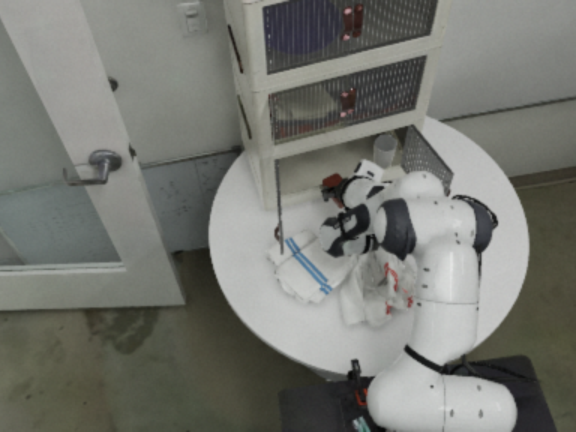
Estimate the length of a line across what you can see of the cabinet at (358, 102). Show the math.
Actual size ≈ 50.7 cm
Opposite edges: (237, 88), (427, 110)
Size in the image = √((427 - 237)² + (110 - 88)²) = 191 px
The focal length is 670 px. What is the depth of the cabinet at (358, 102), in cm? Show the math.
Distance from the camera = focal length · actual size / size in the image = 670 · 50.7 / 191 = 177.8 cm
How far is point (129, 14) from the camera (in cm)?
179.9
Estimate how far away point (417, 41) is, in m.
1.54
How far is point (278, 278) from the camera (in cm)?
184.6
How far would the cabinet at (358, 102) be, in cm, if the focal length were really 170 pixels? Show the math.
Distance from the camera = focal length · actual size / size in the image = 170 · 50.7 / 191 = 45.1 cm
